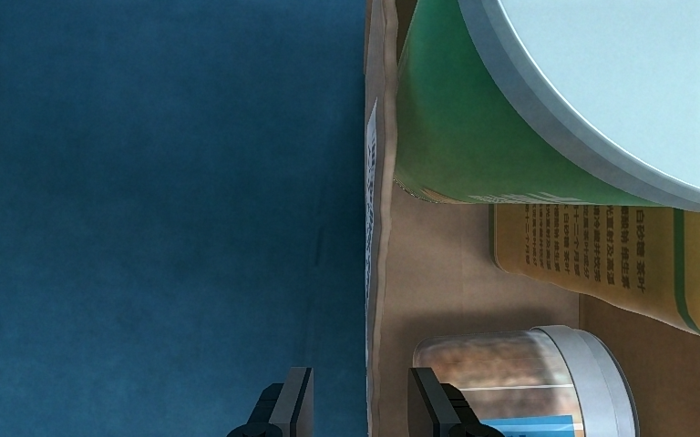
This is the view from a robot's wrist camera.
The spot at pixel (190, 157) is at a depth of 25.3 cm.
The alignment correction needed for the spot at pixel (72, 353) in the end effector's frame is 17.3 cm to the left and 3.1 cm down.
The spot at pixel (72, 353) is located 21.9 cm from the end effector's fingertips.
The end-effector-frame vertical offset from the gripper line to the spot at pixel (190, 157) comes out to 8.9 cm up.
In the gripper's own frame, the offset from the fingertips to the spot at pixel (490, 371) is 6.1 cm to the right, 1.6 cm down and 6.5 cm forward.
